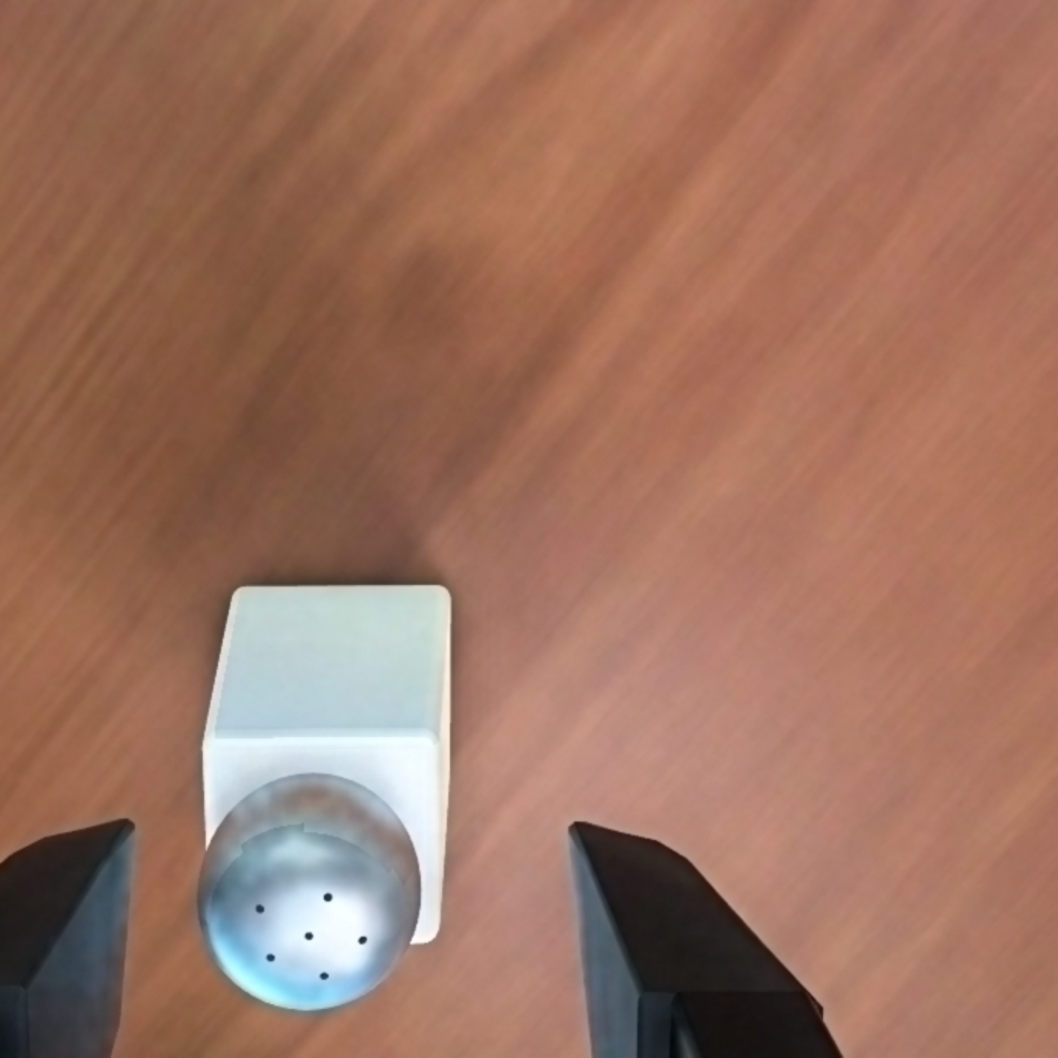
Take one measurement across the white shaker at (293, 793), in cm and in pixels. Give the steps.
True size ≈ 3.1 cm
Edges: (204, 790), (448, 800)
Size in pixels = √((448 - 204)² + (800 - 790)²) = 244 px
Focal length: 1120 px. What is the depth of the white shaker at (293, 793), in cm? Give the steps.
Depth = focal length · true size / size in pixels = 1120 · 3.1 / 244 = 14.2 cm
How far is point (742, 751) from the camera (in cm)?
19.6
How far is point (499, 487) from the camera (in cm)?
18.7
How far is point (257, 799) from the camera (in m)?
0.125
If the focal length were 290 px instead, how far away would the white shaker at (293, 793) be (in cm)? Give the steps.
Depth = focal length · true size / size in pixels = 290 · 3.1 / 244 = 3.7 cm
